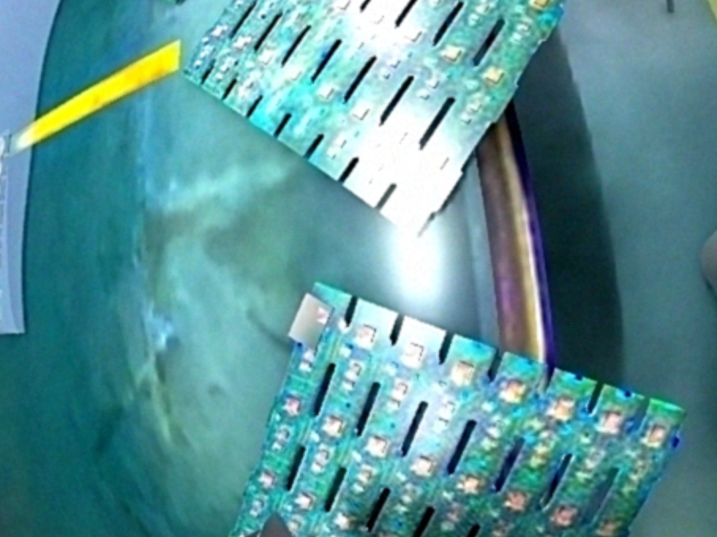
<question>please estimate depth for the circuit board panel @ column 507, row 403
[inches] Tell me briefly.</question>
<answer>The camera is 5.2 inches from the circuit board panel @ column 507, row 403.</answer>
<question>Can you see whether the point at column 199, row 457 or the point at column 386, row 460 is farther from the camera? Tell me briefly.</question>
<answer>That would be the point at column 199, row 457.</answer>
<question>How far into the scene is the point at column 30, row 251, counting from the camera? [inches] Tell me briefly.</question>
<answer>It's roughly 9.0 inches from the lens.</answer>
<question>What distance is the point at column 183, row 525 from the camera at? [inches] Tell me briefly.</question>
<answer>Around 7.1 inches.</answer>
